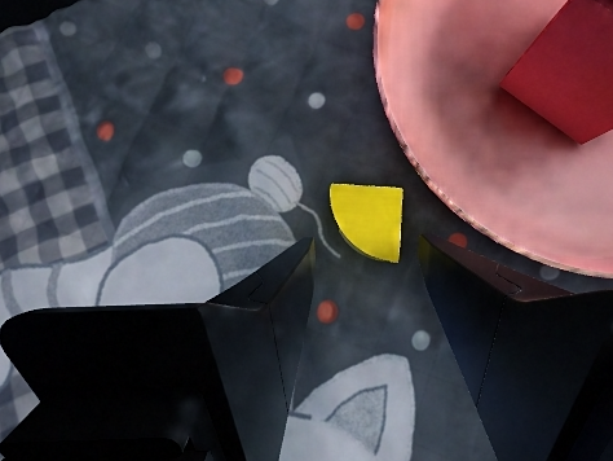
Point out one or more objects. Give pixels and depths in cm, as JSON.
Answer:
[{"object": "red cube", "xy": [611, 43], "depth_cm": 8.5}, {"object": "yellow quarter round block", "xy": [364, 215], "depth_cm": 10.8}]

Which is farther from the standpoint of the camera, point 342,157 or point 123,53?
point 123,53

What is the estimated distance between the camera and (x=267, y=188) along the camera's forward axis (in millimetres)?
142

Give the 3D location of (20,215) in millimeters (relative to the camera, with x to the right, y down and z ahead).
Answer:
(-135, -8, 161)

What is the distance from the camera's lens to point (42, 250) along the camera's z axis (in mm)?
156

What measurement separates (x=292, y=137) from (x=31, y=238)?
0.13 m

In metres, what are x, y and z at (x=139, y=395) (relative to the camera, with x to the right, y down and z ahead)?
(-0.024, 0.024, 0.047)

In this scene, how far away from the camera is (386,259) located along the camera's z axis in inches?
4.15

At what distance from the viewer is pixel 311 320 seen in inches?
5.19

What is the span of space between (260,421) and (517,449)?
0.180ft

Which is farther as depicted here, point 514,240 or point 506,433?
point 514,240

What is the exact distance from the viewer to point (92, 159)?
0.527 feet

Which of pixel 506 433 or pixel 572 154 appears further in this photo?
pixel 572 154

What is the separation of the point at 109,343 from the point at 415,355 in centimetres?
12.0

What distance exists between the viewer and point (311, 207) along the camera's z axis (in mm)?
140

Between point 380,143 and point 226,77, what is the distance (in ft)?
0.28

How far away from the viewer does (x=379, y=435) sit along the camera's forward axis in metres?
0.12

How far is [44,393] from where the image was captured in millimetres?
50
